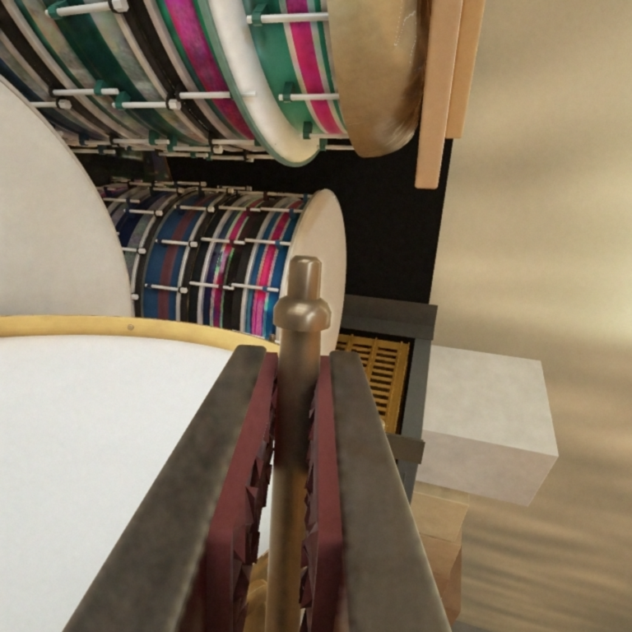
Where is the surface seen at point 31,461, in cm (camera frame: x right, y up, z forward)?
(-10.6, -5.4, 14.6)

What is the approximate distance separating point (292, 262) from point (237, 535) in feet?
0.11

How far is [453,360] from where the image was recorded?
110.1 cm

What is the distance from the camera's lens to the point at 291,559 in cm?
6.6

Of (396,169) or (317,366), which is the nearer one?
(317,366)

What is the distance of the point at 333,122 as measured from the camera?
464 millimetres

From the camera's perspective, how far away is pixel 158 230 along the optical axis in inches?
29.26

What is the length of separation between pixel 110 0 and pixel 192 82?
88 mm

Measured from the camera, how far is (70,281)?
0.38 m

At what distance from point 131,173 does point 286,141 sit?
0.65 m

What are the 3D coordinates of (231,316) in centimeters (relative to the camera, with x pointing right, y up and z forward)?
(-14.5, -0.1, 67.1)

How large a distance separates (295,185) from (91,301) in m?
0.72

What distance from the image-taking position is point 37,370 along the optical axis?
0.23m

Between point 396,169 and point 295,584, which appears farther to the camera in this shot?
point 396,169

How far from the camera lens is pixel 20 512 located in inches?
4.72

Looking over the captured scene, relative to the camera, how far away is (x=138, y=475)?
14.3 cm

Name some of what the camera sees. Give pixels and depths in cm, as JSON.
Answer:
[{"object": "striped drum", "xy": [240, 215], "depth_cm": 73.3}]
